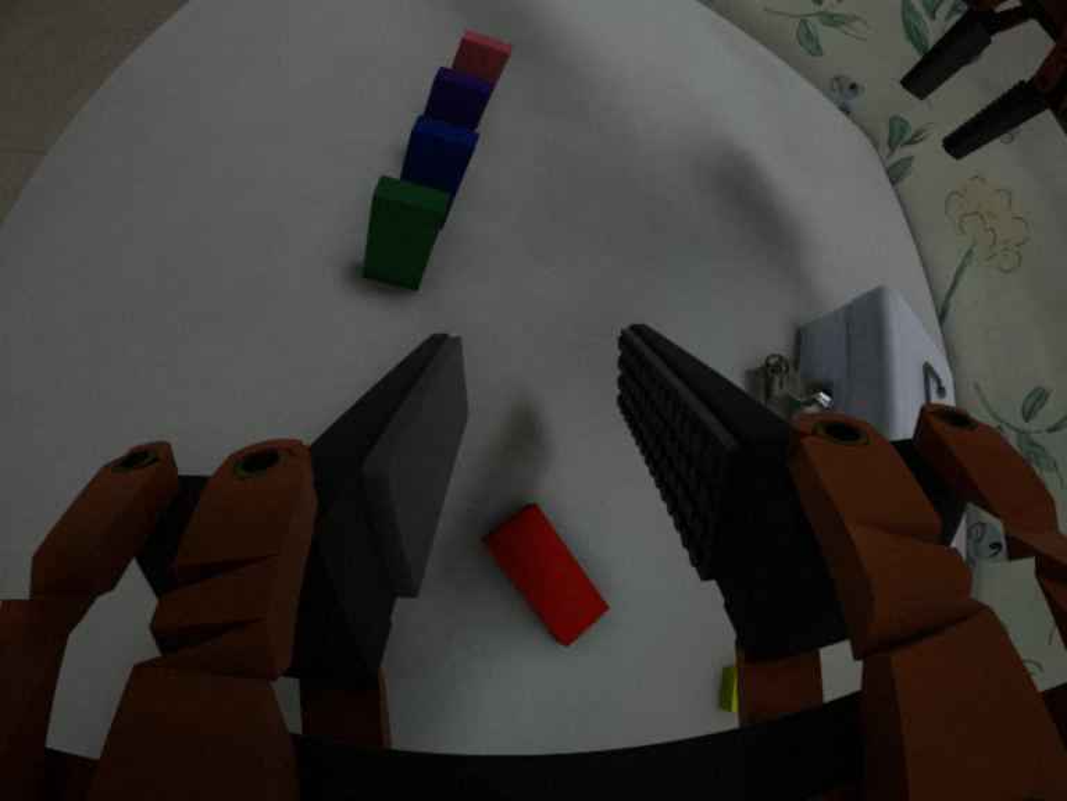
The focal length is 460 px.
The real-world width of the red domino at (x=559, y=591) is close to 2.0 centimeters.
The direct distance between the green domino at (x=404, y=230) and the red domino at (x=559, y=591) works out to 11.1 centimeters.
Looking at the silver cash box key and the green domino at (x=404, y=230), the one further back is the silver cash box key.
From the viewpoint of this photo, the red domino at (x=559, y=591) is 12.9 centimeters away.
